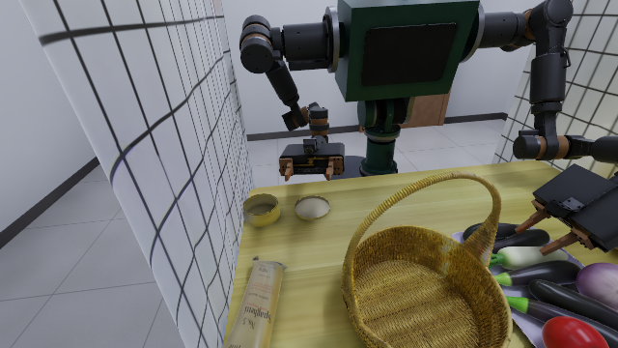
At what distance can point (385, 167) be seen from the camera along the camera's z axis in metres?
0.98

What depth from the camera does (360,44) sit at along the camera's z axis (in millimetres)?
681

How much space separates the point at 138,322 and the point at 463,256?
1.44m

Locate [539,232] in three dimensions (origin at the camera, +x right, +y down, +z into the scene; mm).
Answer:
(486, 123, 564)

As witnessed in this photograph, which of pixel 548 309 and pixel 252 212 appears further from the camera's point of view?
pixel 252 212

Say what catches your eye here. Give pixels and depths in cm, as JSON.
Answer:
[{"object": "wicker basket", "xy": [402, 304], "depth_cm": 47.9}, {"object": "dark eggplant", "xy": [520, 276], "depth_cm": 49.3}, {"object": "tin lid", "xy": [314, 212], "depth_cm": 72.4}, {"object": "round gold tin", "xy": [259, 207], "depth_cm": 75.6}, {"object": "long food package", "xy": [259, 319], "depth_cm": 43.0}]

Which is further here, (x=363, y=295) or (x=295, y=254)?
(x=295, y=254)

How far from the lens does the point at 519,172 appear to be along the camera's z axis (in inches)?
33.36

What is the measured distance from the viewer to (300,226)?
0.68m

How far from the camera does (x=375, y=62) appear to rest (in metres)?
0.71

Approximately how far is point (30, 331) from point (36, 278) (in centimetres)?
37.6

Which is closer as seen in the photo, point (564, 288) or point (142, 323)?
point (564, 288)

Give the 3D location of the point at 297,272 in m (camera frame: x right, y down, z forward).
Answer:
(-0.023, 0.207, 0.563)

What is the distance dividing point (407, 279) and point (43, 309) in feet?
5.86

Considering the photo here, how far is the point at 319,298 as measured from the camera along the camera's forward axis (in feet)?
1.67

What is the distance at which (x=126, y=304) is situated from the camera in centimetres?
134.0

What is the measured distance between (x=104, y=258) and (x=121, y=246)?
0.11 m

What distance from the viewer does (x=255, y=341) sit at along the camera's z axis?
0.40 m
